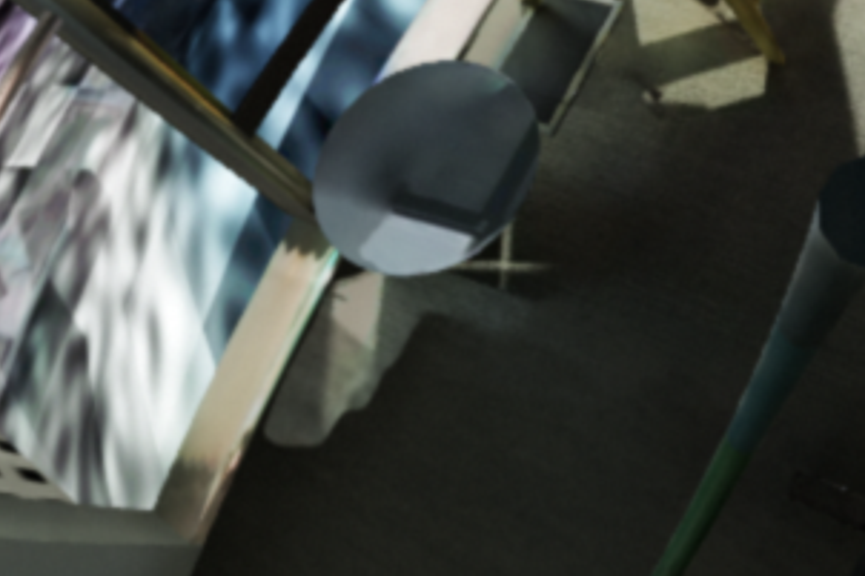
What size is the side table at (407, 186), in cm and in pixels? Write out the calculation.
Actual size ~ 44.0 cm
Opposite edges: (341, 253), (512, 82)
Size in pixels = sqrt((512 - 341)**2 + (253 - 82)**2) = 242 px
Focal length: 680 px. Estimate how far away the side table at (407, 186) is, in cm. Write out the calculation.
Depth = focal length * actual size / size in pixels = 680 * 44.0 / 242 = 123.6 cm
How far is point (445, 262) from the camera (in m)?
1.129
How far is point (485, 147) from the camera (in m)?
1.170
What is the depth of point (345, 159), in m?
1.251
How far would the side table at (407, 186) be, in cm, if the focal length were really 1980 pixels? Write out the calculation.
Depth = focal length * actual size / size in pixels = 1980 * 44.0 / 242 = 360.0 cm
